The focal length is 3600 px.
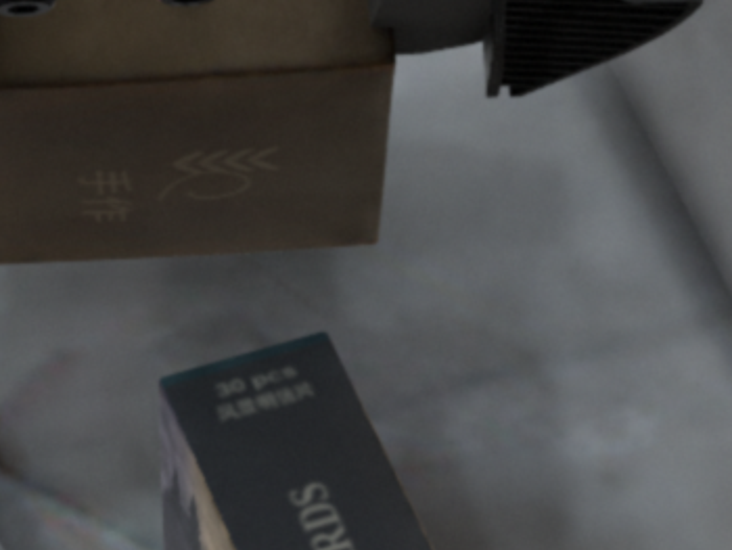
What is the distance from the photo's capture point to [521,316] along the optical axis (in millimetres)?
539

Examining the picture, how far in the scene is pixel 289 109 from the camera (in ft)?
1.507

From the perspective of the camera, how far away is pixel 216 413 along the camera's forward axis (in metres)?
0.454

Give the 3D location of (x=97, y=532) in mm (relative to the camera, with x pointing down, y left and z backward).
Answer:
(37, 38, -510)

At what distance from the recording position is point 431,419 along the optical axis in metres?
0.525

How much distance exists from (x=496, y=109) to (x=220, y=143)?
0.107m

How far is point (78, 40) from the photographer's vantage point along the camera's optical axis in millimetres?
450

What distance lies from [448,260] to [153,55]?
0.352 ft

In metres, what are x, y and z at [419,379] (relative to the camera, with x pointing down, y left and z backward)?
(0.015, -0.008, -0.530)

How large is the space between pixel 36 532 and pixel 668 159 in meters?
0.118

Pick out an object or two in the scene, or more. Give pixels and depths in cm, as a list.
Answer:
- grey card box (256, 461): 44.9 cm

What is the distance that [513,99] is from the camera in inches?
22.36

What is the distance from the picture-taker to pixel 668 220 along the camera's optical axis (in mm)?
551

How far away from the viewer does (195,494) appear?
1.491 feet

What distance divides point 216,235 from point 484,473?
0.184 feet
